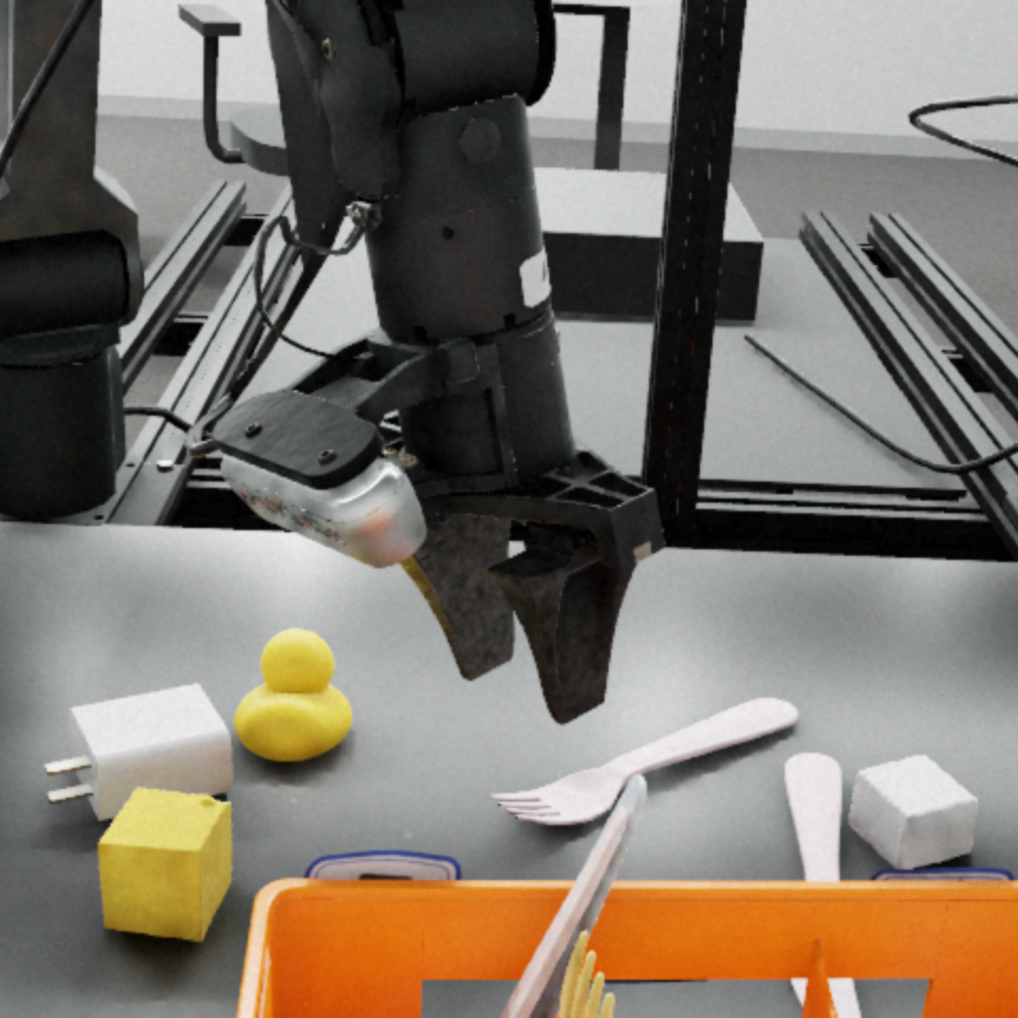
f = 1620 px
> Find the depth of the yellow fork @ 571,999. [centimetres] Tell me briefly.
Its depth is about 32.0 centimeters.
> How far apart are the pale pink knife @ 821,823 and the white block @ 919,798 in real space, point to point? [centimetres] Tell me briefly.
Approximately 3.9 centimeters.
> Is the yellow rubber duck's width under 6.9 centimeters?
Yes.
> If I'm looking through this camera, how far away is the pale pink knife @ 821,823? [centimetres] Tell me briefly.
Looks like 61.4 centimeters.
